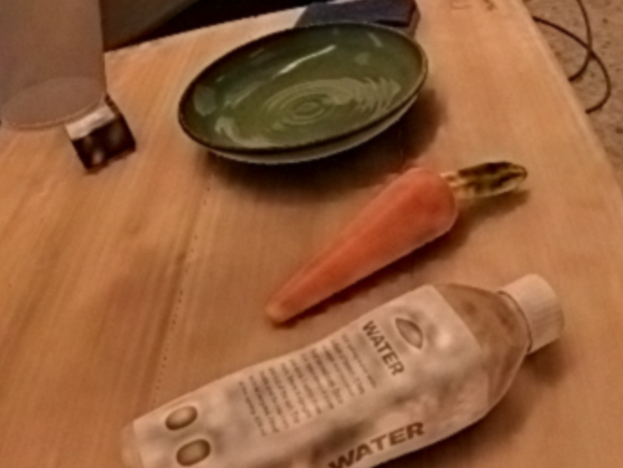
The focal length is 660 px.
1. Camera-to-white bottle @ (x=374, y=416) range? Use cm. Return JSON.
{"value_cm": 26.2}
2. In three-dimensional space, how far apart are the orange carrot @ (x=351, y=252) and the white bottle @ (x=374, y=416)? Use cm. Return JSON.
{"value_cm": 12.7}
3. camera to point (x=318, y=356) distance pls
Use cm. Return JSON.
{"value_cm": 28.1}
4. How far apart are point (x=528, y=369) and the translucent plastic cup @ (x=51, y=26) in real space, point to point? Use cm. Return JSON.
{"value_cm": 29.4}
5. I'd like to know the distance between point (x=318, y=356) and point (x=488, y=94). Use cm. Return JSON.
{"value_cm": 31.7}
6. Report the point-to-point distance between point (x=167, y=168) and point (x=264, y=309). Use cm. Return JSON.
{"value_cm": 19.6}
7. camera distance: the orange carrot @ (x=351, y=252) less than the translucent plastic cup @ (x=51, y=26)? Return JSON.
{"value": false}
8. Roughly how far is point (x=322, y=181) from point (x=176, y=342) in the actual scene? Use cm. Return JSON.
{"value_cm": 16.1}
